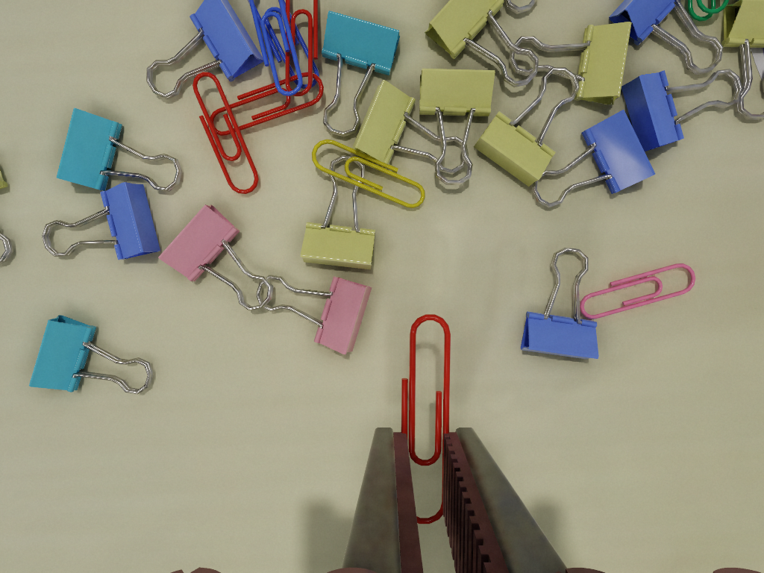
**Question:** For the blue binder clip seen at (133, 210), what's the left/right correction for the gripper? Use metres. Roughly is fine. Just the number. Count right as positive.
**Answer:** -0.08

**Question:** For the teal binder clip seen at (342, 42), what's the left/right correction for the gripper? Use metres. Roughly is fine. Just the number. Positive means right.
**Answer:** -0.02

**Question:** Where is the yellow binder clip seen at (472, 85) relative to my fingertips, in my own frame? Use metres. Roughly is fine. Just the number. Count right and down and forward as positive.
**Answer:** [0.01, -0.09, 0.03]

**Question:** What vertical jog, in the gripper frame, puts the fingertips in line with the blue binder clip seen at (133, 210)? Use metres. Roughly is fine. Just the number. Count down as positive.
**Answer:** -0.06

**Question:** From the fingertips, how far forward (along the gripper axis) is the blue binder clip seen at (133, 210)? Use metres. Roughly is fine. Just the number.
**Answer:** 0.03

